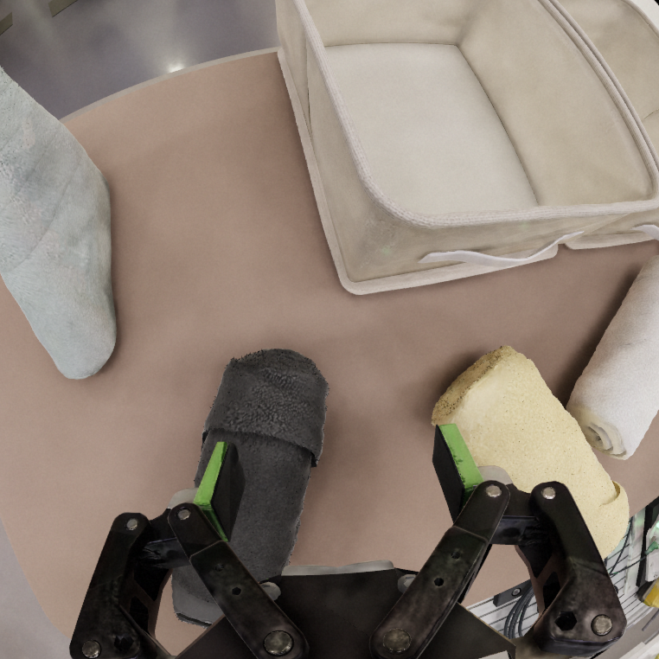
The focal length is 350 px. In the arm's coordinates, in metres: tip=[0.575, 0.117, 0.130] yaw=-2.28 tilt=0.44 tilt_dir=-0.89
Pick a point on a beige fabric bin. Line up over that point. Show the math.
Beige fabric bin: at (451, 99)
Going straight down, the gripper lands at: (325, 402)
Offset right in the picture ≈ 0.150 m
Offset up in the picture ≈ 0.276 m
Picture right, in the arm's axes = (cos(yaw), sin(yaw)) = (cos(-2.28), sin(-2.28)) = (-0.651, -0.759)
Picture up, in the arm's axes = (-sin(yaw), cos(yaw)) = (0.759, -0.651)
Move = offset right × picture right + offset up × picture up = 0.150 × (-0.651, -0.759) + 0.276 × (0.759, -0.651) = (0.112, -0.294) m
Goal = tip + move = (0.575, 0.117) + (0.112, -0.294) = (0.687, -0.177) m
Length of the move = √(0.112² + (-0.294)²) = 0.315 m
Lined up already (within 0.02 m)? 0.315 ≥ 0.02, so no
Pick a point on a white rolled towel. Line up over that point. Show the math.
White rolled towel: at (612, 378)
Going straight down, the gripper lands at: (325, 402)
Offset right in the picture ≈ 0.226 m
Offset up in the picture ≈ -0.004 m
Picture right, in the arm's axes = (cos(yaw), sin(yaw)) = (cos(-2.28), sin(-2.28)) = (-0.651, -0.759)
Picture up, in the arm's axes = (-sin(yaw), cos(yaw)) = (0.759, -0.651)
Move = offset right × picture right + offset up × picture up = 0.226 × (-0.651, -0.759) + (-0.004) × (0.759, -0.651) = (-0.150, -0.169) m
Goal = tip + move = (0.575, 0.117) + (-0.150, -0.169) = (0.425, -0.052) m
Length of the move = √((-0.150)² + (-0.169)²) = 0.226 m
Lined up already (within 0.02 m)? 0.226 ≥ 0.02, so no
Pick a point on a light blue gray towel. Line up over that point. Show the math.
Light blue gray towel: at (20, 189)
Going straight down, the gripper lands at: (325, 402)
Offset right in the picture ≈ -0.182 m
Offset up in the picture ≈ 0.154 m
Picture right, in the arm's axes = (cos(yaw), sin(yaw)) = (cos(-2.28), sin(-2.28)) = (-0.651, -0.759)
Picture up, in the arm's axes = (-sin(yaw), cos(yaw)) = (0.759, -0.651)
Move = offset right × picture right + offset up × picture up = -0.182 × (-0.651, -0.759) + 0.154 × (0.759, -0.651) = (0.235, 0.038) m
Goal = tip + move = (0.575, 0.117) + (0.235, 0.038) = (0.810, 0.155) m
Length of the move = √(0.235² + 0.038²) = 0.238 m
Lined up already (within 0.02 m)? 0.238 ≥ 0.02, so no
